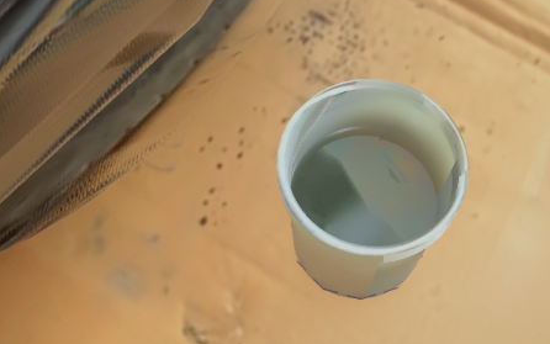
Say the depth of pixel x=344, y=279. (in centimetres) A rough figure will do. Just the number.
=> 66
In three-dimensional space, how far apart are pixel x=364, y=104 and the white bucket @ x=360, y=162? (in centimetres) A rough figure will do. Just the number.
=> 5
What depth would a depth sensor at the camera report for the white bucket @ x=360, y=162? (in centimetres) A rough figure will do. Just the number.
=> 68
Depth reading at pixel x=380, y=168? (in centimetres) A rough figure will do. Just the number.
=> 67
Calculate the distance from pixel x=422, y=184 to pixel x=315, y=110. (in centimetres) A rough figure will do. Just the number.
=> 10
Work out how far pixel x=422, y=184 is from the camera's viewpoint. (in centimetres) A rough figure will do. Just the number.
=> 67
